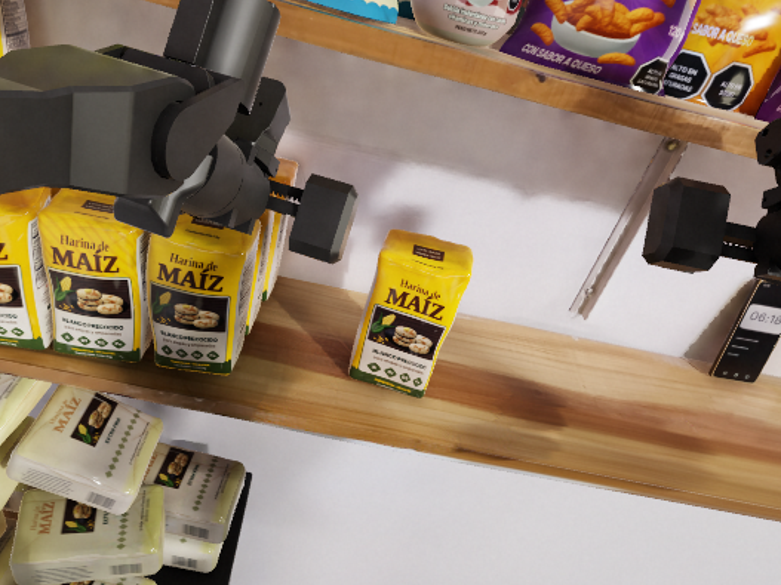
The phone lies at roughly 0.801 m from the camera.
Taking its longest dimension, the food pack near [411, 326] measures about 0.202 m.
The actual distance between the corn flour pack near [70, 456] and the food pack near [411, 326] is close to 0.438 m.
